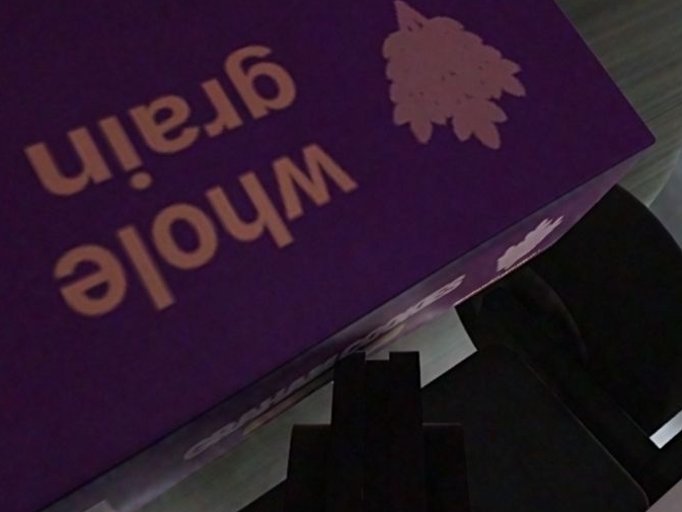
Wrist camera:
Query: Checking: how far is the point at 310,332 from my camera right now? I need it in cm.
Result: 9.8
Query: Distance of the point at 639,84 from the lens? I need it in cm.
Result: 54.5
Query: From the camera's point of view, is the point at 668,502 or the point at 108,469 farther away?
Result: point at 668,502
Query: The point at 578,270 is how far from the camera? I need it in cm.
Result: 38.3
Query: How far does the camera sit from the point at 126,491? I need it in cm.
Result: 9.8
Query: Camera distance of the point at 112,97? I need it in cm.
Result: 10.2
Query: Can you estimate how far the point at 112,97 is from the point at 126,491? I need it in cm.
Result: 5.5
